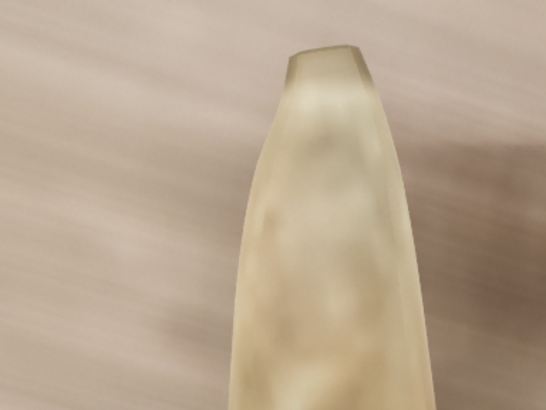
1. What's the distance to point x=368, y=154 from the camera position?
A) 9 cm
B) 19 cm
A)
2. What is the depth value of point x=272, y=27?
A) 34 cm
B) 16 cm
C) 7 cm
B)
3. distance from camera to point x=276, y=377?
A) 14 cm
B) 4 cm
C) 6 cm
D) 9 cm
D)
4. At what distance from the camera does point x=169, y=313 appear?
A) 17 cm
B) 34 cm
A)
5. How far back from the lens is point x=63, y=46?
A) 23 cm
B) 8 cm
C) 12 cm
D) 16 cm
D)
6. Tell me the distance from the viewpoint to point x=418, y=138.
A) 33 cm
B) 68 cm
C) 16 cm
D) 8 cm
C)
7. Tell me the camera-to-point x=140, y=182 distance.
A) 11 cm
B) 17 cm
B)
